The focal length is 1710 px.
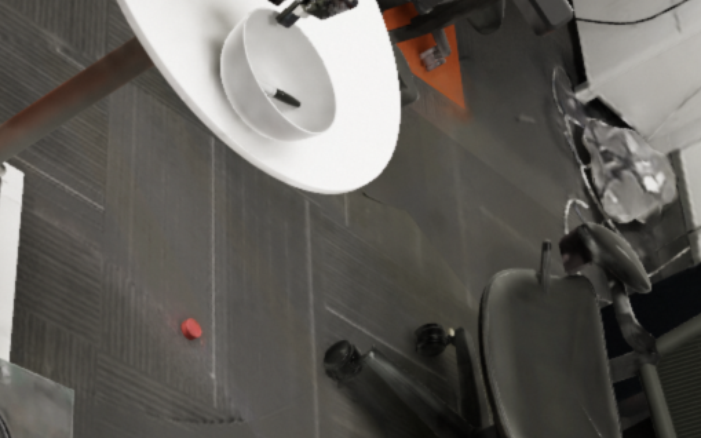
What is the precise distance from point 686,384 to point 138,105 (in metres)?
1.175

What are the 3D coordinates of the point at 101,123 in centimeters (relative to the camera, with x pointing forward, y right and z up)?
(309.4, -45.1, 17.3)

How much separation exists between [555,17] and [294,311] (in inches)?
72.63

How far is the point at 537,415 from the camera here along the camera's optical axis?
3067mm

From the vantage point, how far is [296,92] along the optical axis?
2144 mm

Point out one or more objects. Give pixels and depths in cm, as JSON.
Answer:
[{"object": "bowl", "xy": [254, 46], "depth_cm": 212.2}]

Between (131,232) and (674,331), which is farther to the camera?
(674,331)

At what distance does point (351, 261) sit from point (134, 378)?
2.720 feet

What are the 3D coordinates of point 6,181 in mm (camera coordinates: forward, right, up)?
(2818, -567, 62)

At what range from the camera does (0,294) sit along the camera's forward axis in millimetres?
2694

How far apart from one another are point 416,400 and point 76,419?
32.35 inches

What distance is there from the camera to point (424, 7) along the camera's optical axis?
159.8cm

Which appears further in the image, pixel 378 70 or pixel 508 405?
pixel 508 405

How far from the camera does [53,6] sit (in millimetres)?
3127

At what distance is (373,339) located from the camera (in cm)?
353.0

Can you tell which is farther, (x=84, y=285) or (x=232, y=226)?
(x=232, y=226)

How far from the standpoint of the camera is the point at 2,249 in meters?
2.739

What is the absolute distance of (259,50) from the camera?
2129mm
